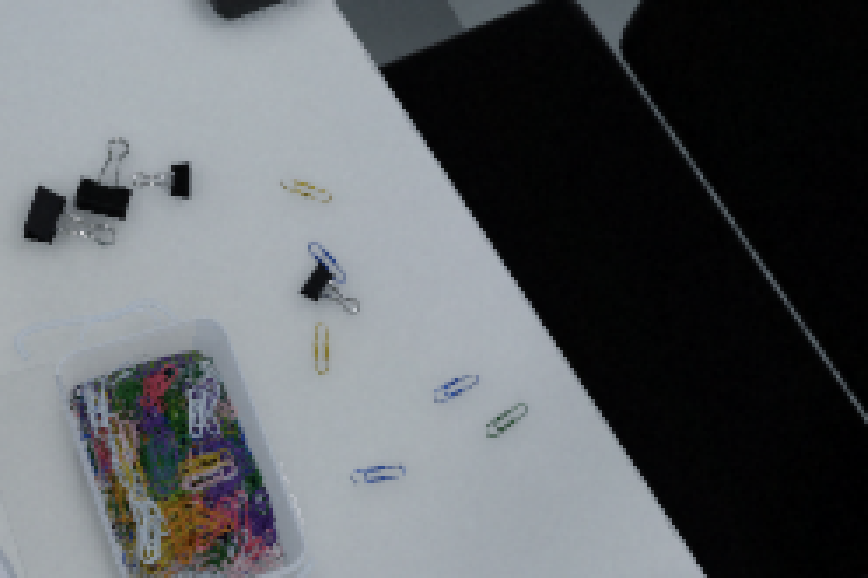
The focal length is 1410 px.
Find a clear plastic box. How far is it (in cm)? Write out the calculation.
Pixel: (82, 565)
Edge pixels: (7, 514), (265, 428)
Apparent size = sqrt((265 - 7)^2 + (514 - 428)^2) = 272 px
Physical size: about 13.7 cm
Distance = focal length * physical size / apparent size = 1410 * 13.7 / 272 = 71.0 cm
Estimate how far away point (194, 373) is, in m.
0.76
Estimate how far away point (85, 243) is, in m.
0.79
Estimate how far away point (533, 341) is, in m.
0.82
